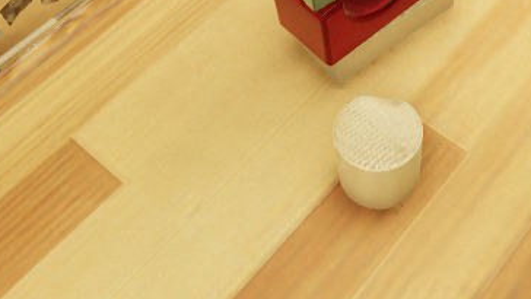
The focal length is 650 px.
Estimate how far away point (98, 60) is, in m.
0.26
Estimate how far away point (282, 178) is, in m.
0.23
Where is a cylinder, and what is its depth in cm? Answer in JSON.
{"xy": [378, 168], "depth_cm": 19.7}
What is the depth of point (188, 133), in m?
0.24
